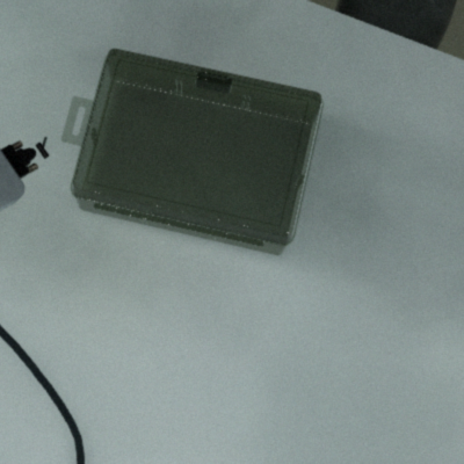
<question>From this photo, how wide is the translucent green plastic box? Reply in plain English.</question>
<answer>About 121 millimetres.</answer>
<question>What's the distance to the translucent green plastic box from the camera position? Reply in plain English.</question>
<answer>The camera is 940 millimetres from the translucent green plastic box.</answer>
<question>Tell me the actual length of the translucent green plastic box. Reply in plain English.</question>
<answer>I'd put the translucent green plastic box at 180 millimetres.</answer>
